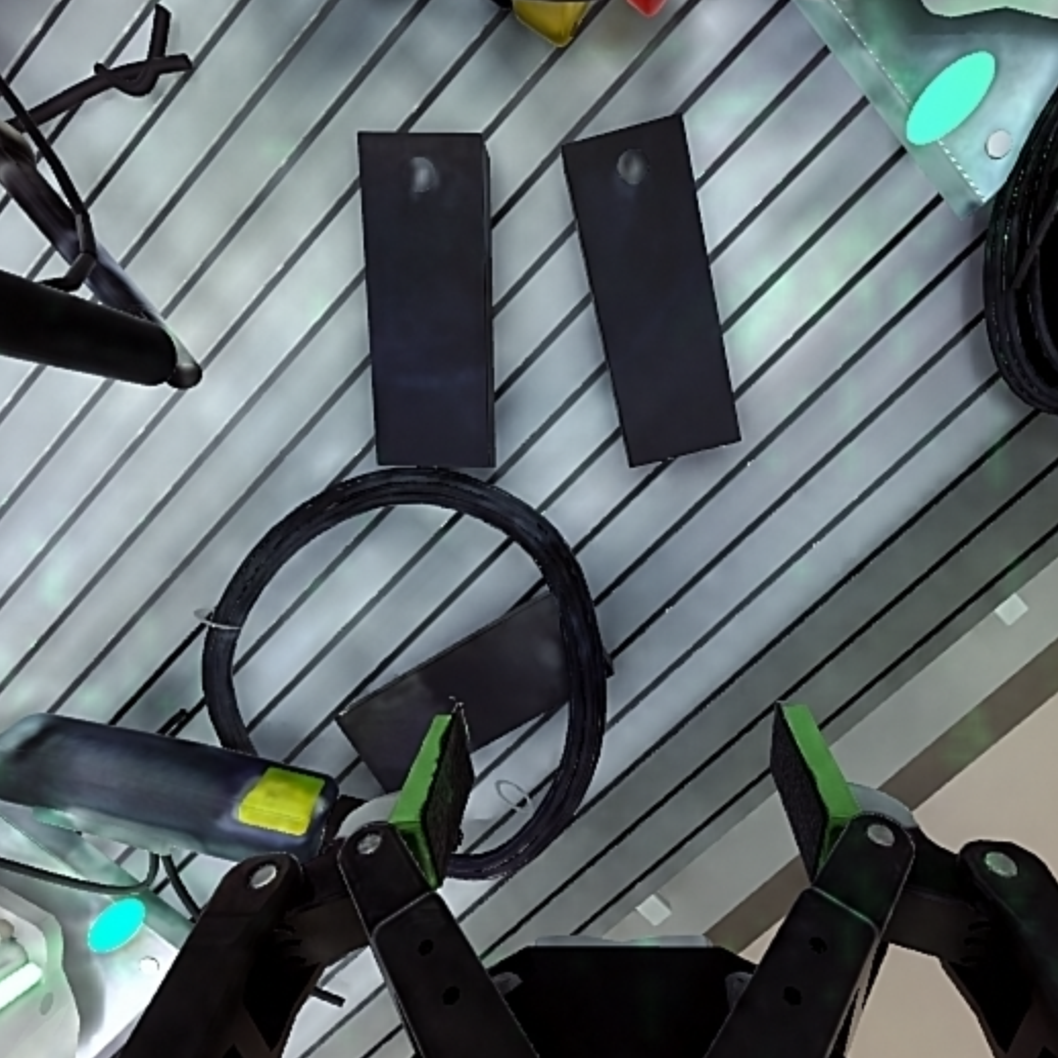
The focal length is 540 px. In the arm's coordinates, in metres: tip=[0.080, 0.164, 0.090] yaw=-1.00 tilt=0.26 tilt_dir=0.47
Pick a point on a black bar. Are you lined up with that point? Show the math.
Black bar: pixel (640, 186)
Where the gripper would land: (611, 606)
Offset right in the picture ≈ 0.021 m
Offset up in the picture ≈ 0.206 m
Picture right, in the arm's axes = (cos(yaw), sin(yaw)) = (cos(-1.00), sin(-1.00)) = (0.540, -0.841)
Picture up, in the arm's axes = (-sin(yaw), cos(yaw)) = (0.841, 0.540)
Move = offset right · picture right + offset up · picture up = 0.021 · (0.540, -0.841) + 0.206 · (0.841, 0.540) = (0.185, 0.094) m
New position = tip + move = (0.080, 0.164) + (0.185, 0.094) = (0.265, 0.258) m
Length of the move = √(0.185² + 0.094²) = 0.208 m
Lined up (within 0.02 m)? 0.208 ≥ 0.02, so no
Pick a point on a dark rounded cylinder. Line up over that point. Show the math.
Dark rounded cylinder: pixel (272, 813)
Where the gripper would land: (611, 606)
Offset right in the picture ≈ -0.176 m
Offset up in the picture ≈ -0.088 m
Picture right, in the arm's axes = (cos(yaw), sin(yaw)) = (cos(-1.00), sin(-1.00)) = (0.540, -0.841)
Picture up, in the arm's axes = (-sin(yaw), cos(yaw)) = (0.841, 0.540)
Move = offset right · picture right + offset up · picture up = -0.176 · (0.540, -0.841) + (-0.088) · (0.841, 0.540) = (-0.169, 0.100) m
New position = tip + move = (0.080, 0.164) + (-0.169, 0.100) = (-0.089, 0.264) m
Length of the move = √((-0.169)² + 0.100²) = 0.196 m
Lined up already (within 0.02 m)? 0.196 ≥ 0.02, so no
